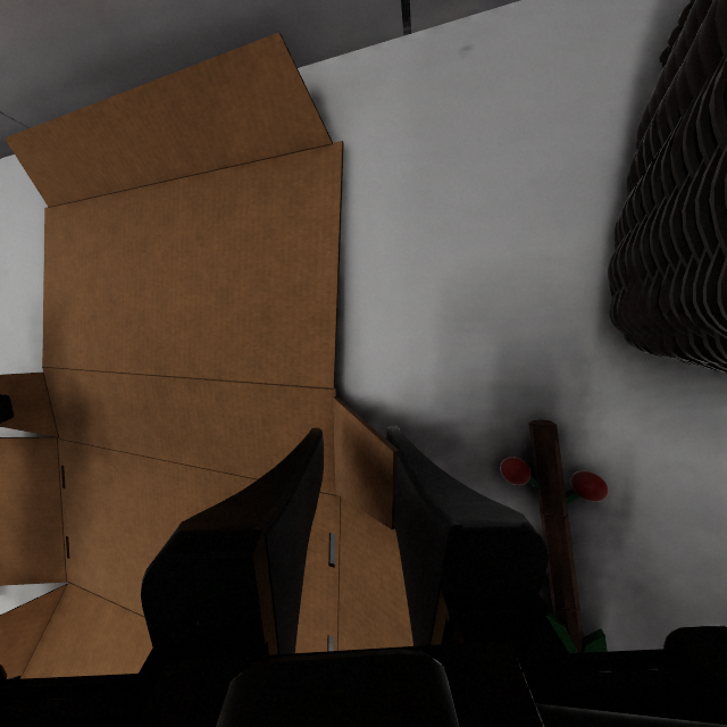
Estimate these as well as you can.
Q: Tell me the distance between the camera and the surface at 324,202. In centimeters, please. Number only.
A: 15.1
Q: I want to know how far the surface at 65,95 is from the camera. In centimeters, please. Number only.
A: 20.5
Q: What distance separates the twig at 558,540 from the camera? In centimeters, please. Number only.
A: 12.1
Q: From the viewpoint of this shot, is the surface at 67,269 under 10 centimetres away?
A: nope
